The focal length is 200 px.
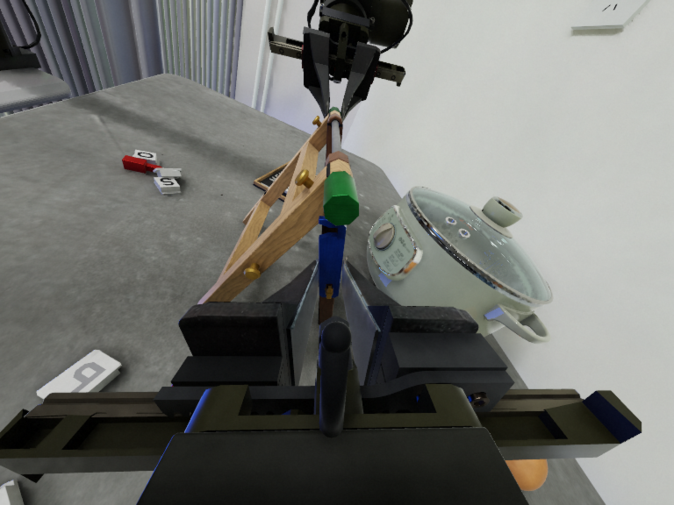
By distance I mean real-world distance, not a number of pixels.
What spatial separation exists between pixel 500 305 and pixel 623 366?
0.691ft

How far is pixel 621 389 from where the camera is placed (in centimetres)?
25.4

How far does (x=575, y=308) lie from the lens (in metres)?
0.302

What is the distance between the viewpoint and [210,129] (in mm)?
455

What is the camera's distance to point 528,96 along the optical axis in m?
0.415

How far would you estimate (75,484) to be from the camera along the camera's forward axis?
0.112 meters

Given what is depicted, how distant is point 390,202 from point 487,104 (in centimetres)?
32.6

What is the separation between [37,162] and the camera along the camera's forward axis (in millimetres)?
228

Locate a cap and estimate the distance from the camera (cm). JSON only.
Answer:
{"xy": [334, 204], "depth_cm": 8.2}

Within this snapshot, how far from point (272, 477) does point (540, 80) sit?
0.681 meters

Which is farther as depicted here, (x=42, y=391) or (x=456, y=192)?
(x=456, y=192)

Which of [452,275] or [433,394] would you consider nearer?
[433,394]

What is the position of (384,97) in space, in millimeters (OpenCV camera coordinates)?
(240, -778, 996)

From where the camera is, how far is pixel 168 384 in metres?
0.154

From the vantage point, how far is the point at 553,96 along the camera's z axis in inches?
14.88

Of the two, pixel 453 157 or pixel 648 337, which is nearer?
pixel 648 337

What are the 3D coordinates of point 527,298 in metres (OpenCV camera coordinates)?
(0.203, 0.049, 0.212)

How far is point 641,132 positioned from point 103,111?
830mm
